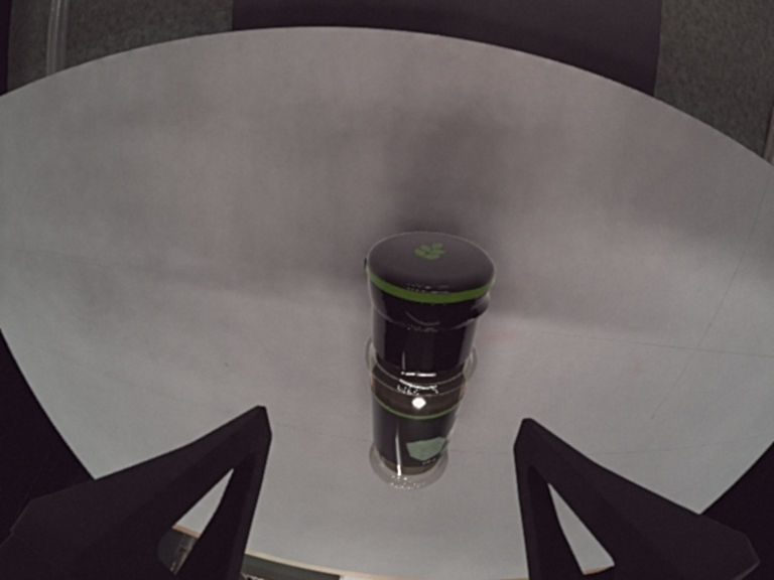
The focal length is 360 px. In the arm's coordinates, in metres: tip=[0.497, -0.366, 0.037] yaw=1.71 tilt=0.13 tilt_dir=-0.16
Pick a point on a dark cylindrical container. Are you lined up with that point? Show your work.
Dark cylindrical container: pixel (409, 322)
Spot straight below the gripper: (397, 391)
Error right in the picture ~ 0.002 m
Error up in the picture ~ 0.030 m
Picture right, in the arm's axes = (cos(yaw), sin(yaw)) = (cos(1.71), sin(1.71)) = (-0.139, 0.990)
Picture up, in the arm's axes = (-sin(yaw), cos(yaw)) = (-0.990, -0.139)
Move = error right * picture right + error up * picture up = 0.002 * (-0.139, 0.990) + 0.030 * (-0.990, -0.139) = (-0.030, -0.002) m
Target = tip + move = (0.497, -0.366) + (-0.030, -0.002) = (0.467, -0.368) m
Length of the move = sqrt((-0.030)**2 + (-0.002)**2) = 0.030 m
Lined up (within 0.02 m)? 0.030 >= 0.02, so no
